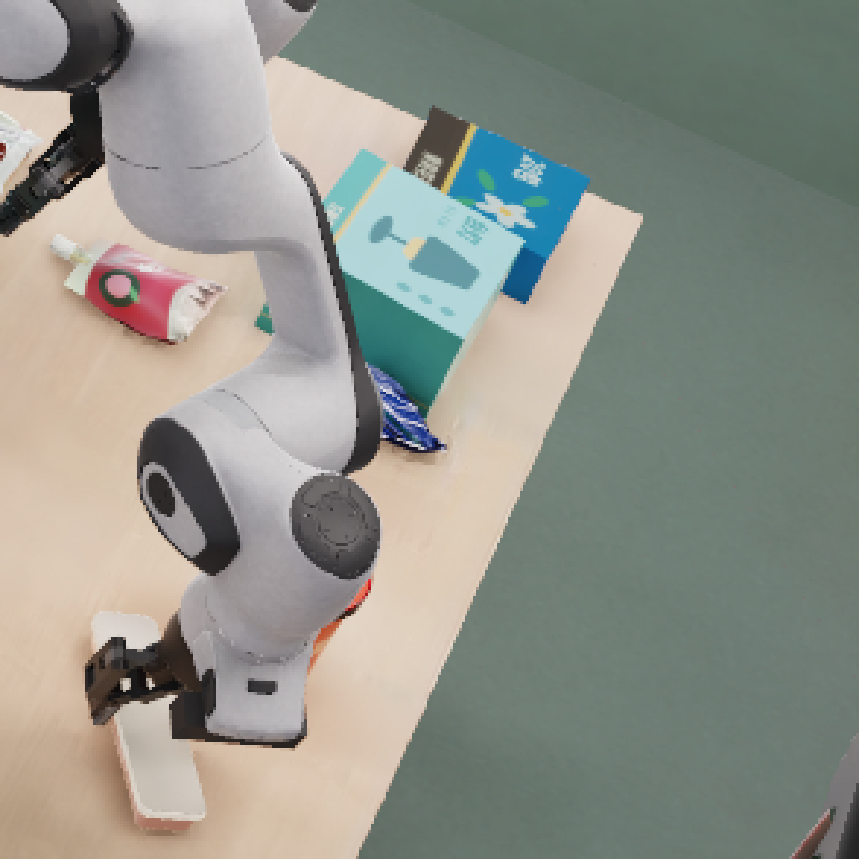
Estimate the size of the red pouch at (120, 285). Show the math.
True span ≈ 10.5 cm
Edge pixels: (76, 267), (201, 318)
Span in the image = √((201 - 76)² + (318 - 267)²) = 135 px
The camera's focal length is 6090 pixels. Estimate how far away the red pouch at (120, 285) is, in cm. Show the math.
Distance = focal length × true span / span in the image = 6090 × 10.5 / 135 = 473.7 cm
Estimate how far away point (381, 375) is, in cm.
467.3
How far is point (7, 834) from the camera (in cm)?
422.1
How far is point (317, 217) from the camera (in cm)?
405.8
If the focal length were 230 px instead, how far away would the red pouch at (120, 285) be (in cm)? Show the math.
Distance = focal length × true span / span in the image = 230 × 10.5 / 135 = 17.9 cm
